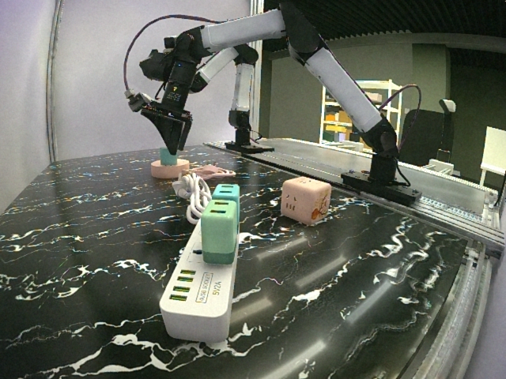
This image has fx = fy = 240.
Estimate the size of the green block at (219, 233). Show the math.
True span: about 5.7 cm
Opposite edges: (219, 199), (219, 264)
Apparent span = 264 - 199 = 65 px
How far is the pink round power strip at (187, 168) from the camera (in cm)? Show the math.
True span: about 20.6 cm
Opposite edges: (151, 167), (231, 170)
Apparent span = sqrt((231 - 151)^2 + (170 - 167)^2) = 80 px
Depth = focal length * true span / apparent span = 240 * 20.6 / 80 = 61.8 cm
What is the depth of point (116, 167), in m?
0.65
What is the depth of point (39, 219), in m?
0.30
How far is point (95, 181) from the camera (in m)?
0.51
